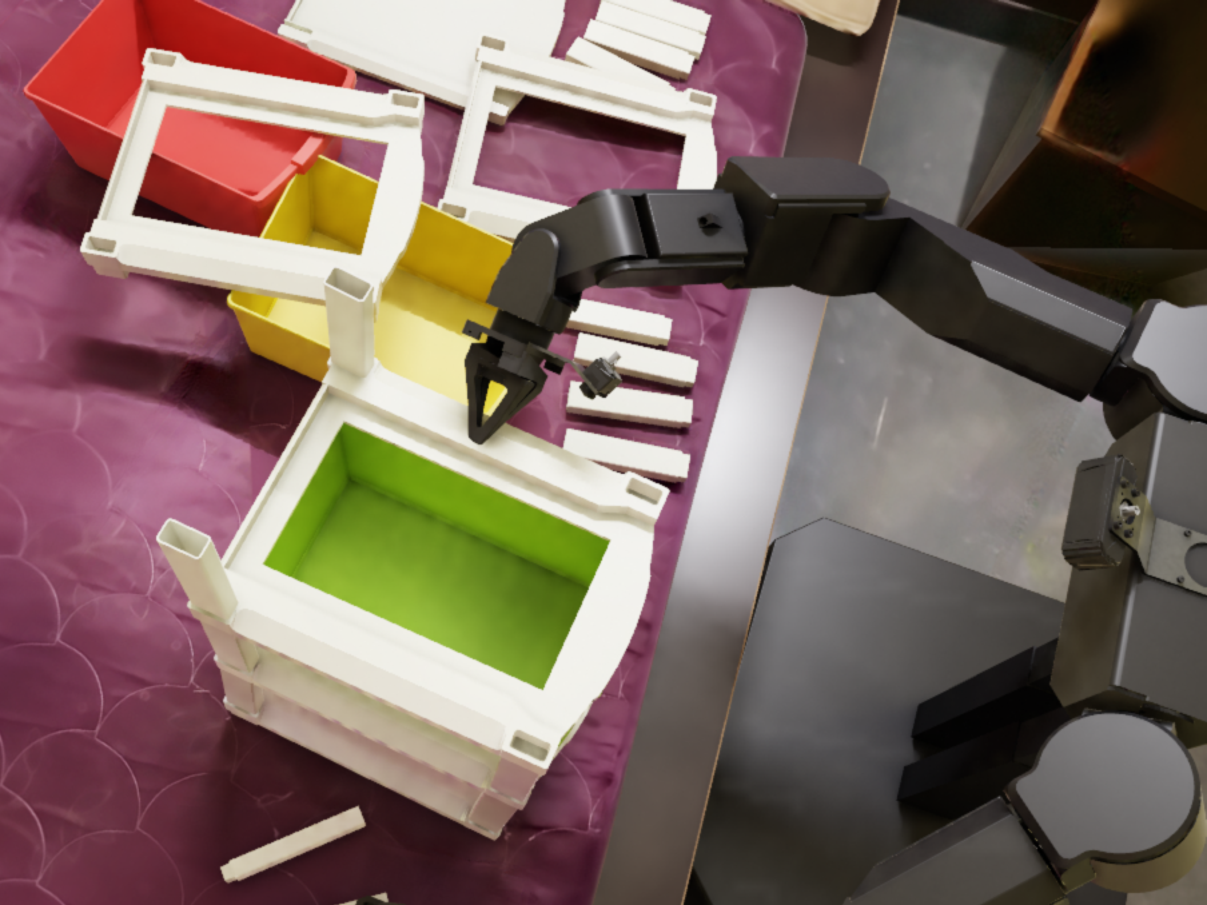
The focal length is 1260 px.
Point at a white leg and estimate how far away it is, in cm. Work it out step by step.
Position in the image: (624, 48)
Edge pixels: (586, 32), (690, 68)
Size in the image = sqrt((690 - 586)^2 + (68 - 32)^2) = 110 px
Real size ≈ 15.9 cm
Depth = focal length * real size / size in the image = 1260 * 15.9 / 110 = 182.1 cm
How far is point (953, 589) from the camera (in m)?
1.885
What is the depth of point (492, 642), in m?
1.303
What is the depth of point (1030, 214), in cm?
221.4
